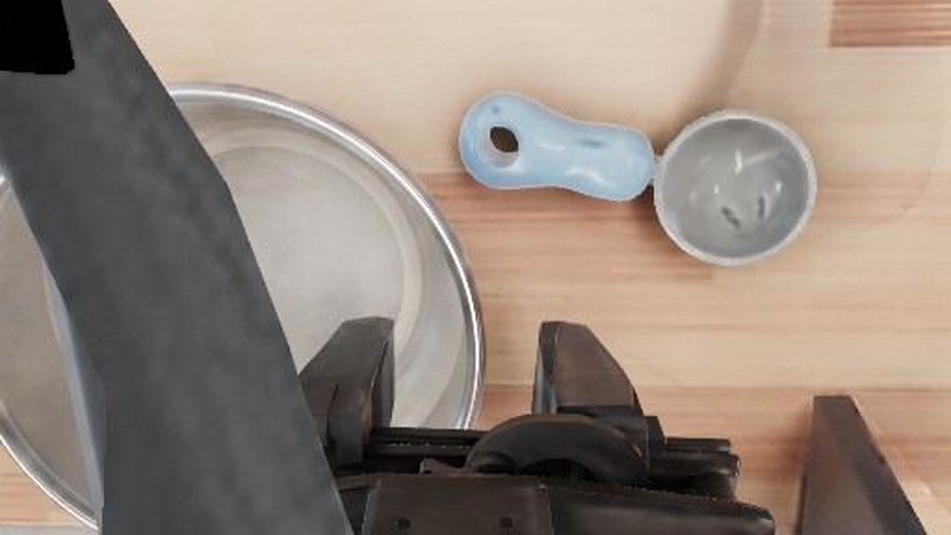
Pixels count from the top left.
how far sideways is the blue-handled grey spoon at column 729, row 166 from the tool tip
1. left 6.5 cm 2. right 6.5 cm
2. right 6.5 cm
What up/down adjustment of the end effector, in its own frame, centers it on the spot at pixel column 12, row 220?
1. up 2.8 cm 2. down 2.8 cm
1. up 2.8 cm
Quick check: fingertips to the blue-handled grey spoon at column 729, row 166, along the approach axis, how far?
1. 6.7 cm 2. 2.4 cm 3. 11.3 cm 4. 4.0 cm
4. 4.0 cm
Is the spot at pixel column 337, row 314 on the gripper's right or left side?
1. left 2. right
1. left
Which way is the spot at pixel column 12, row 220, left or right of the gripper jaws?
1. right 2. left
2. left
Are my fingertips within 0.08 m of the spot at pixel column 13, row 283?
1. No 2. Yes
1. No
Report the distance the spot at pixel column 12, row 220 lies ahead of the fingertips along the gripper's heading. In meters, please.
0.014 m
